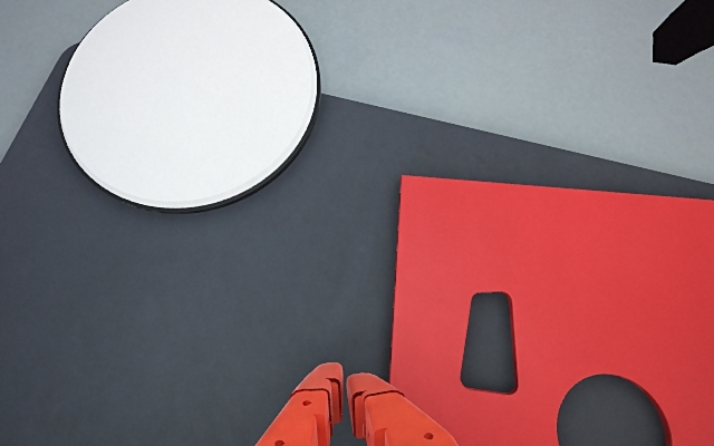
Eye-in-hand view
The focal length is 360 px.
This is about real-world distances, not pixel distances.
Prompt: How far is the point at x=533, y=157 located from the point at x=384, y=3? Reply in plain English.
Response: I get 3.9 in.

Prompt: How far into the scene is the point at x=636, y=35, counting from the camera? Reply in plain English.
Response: Maybe 6.5 in.

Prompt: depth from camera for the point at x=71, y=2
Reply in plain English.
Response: Roughly 6.6 in.

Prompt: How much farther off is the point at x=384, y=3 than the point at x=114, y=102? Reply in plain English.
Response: The point at x=384, y=3 is farther by 0.9 in.

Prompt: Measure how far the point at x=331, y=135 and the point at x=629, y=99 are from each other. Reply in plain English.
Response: About 5.2 in, straight-line.

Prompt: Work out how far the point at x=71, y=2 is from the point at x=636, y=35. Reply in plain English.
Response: My estimate is 10.3 in.

